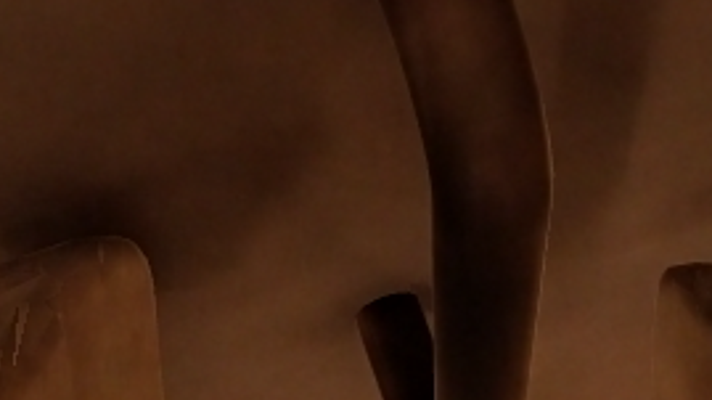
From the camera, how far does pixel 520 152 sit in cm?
9.4

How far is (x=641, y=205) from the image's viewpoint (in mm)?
179

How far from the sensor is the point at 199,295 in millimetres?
165

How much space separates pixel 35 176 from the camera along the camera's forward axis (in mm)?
137

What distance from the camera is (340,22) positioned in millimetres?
131

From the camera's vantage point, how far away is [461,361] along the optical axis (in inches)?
4.54

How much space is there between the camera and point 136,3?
12.1 centimetres

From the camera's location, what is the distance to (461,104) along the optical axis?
0.09 metres

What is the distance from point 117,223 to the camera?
0.15 m
